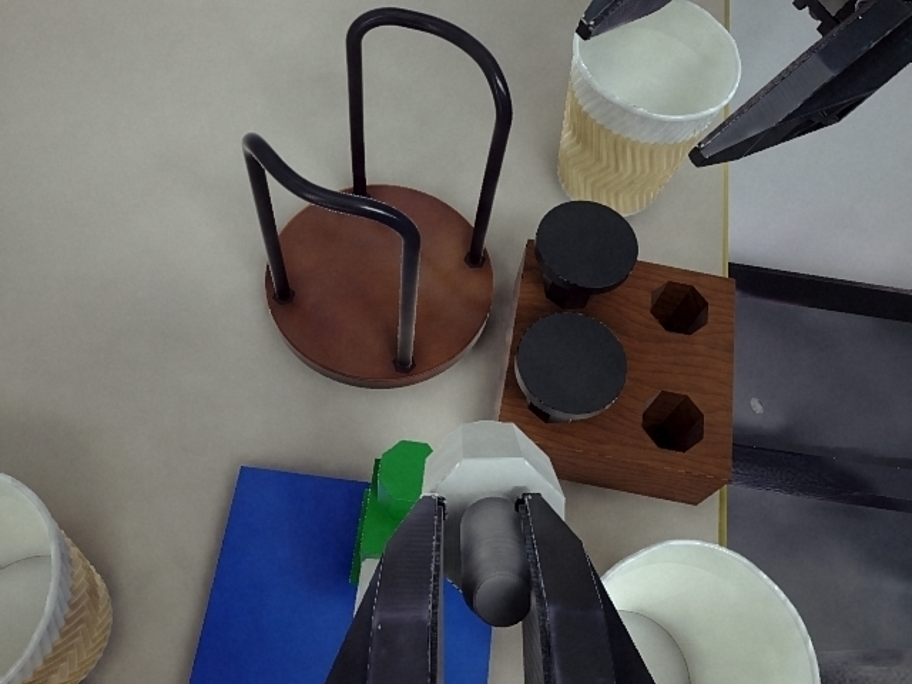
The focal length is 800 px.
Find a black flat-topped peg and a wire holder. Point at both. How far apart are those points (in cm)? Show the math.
Black flat-topped peg: at (589, 255), depth ≈ 30.7 cm
Wire holder: at (379, 315), depth ≈ 35.8 cm
Difference in the image plane ≈ 8.7 cm
Depth difference = 35.8 - 30.7 = 5.1 cm
Total distance = √(difference in the image plane² + depth difference²) = √(8.7² + 5.1²) = 10.1 cm
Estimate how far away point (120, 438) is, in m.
0.334
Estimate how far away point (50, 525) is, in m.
0.235
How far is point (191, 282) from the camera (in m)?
0.368
